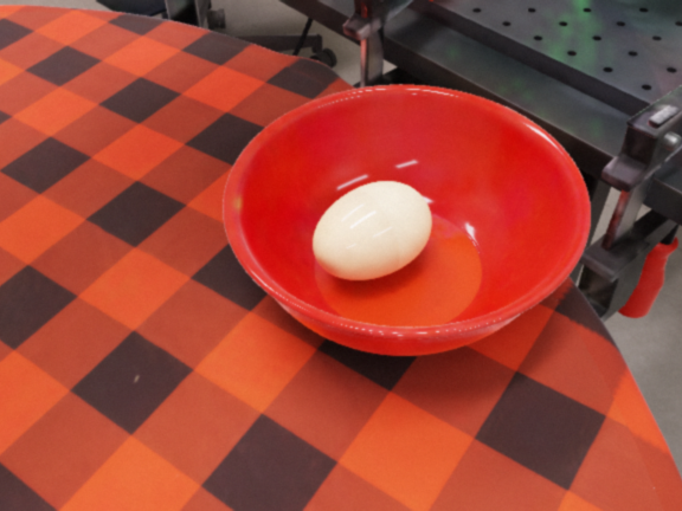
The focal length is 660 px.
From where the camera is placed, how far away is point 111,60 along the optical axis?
484 mm

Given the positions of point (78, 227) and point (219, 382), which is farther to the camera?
point (78, 227)

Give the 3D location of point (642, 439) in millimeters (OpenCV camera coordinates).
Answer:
(124, 76, 277)

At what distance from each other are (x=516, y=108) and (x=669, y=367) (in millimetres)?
921

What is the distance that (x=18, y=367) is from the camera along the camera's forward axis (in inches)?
12.10

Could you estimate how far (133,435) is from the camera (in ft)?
0.93

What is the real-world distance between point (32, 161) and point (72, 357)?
6.32 inches

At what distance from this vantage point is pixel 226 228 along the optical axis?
0.938 feet

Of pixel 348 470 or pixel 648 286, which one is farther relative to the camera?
pixel 648 286

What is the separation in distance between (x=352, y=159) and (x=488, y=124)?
7.4cm

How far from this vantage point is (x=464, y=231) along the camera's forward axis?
35.5cm

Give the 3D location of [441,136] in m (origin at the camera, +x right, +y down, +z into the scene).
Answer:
(0.054, -0.064, 0.360)

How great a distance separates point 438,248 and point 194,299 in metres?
0.13

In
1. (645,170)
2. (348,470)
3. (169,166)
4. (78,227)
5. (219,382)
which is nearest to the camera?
(348,470)

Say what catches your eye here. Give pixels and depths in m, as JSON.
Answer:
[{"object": "egg", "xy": [366, 228], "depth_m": 0.302}]

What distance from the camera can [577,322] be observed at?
317 millimetres

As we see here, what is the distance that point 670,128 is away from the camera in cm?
31.8

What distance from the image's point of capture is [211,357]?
309mm
